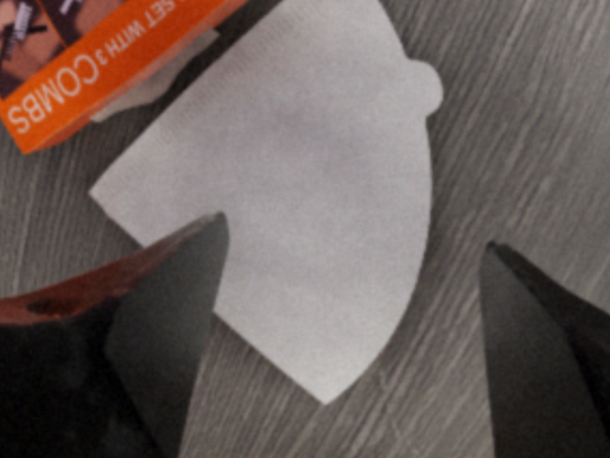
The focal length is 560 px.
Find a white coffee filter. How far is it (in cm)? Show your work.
Position in the image: (358, 159)
Edge pixels: (207, 68), (417, 278)
Apparent size = √((417 - 207)² + (278 - 68)²) = 297 px
Physical size ≈ 9.7 cm
Distance = focal length · physical size / apparent size = 560 · 9.7 / 297 = 18.3 cm
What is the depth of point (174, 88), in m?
0.177
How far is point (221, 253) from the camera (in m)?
0.143
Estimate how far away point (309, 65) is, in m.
0.171
